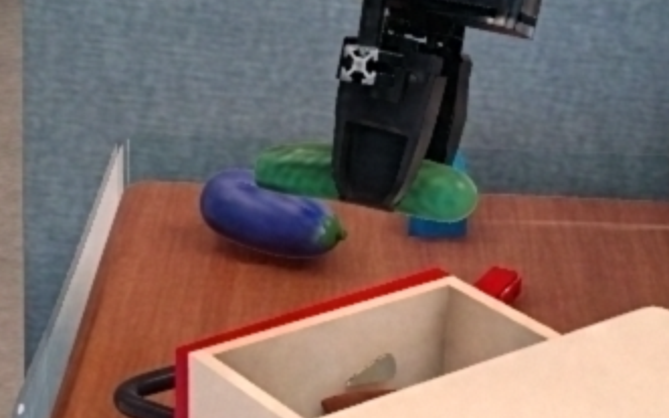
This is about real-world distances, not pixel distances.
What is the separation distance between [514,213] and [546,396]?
1.293 ft

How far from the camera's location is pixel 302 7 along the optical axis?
97.7 cm

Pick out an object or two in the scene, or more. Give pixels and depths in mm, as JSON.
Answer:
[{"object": "purple toy eggplant", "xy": [279, 221], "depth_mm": 852}]

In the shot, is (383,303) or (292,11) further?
(292,11)

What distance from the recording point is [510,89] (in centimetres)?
98.7

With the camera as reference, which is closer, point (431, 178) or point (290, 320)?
point (431, 178)

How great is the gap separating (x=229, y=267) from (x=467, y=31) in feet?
0.698

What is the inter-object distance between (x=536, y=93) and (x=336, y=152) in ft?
1.504

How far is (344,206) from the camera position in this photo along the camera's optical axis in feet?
3.052

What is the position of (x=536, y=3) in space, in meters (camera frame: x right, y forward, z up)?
(0.061, 0.554, 0.063)

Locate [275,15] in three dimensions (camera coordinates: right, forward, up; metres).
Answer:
(-0.031, 0.977, 0.104)

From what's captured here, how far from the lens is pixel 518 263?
87.4 centimetres

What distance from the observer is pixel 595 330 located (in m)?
0.583

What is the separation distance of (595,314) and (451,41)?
261 mm

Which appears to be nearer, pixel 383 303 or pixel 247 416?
pixel 247 416

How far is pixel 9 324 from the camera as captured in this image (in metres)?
2.253

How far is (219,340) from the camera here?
24.02 inches

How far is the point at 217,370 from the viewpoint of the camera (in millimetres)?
586
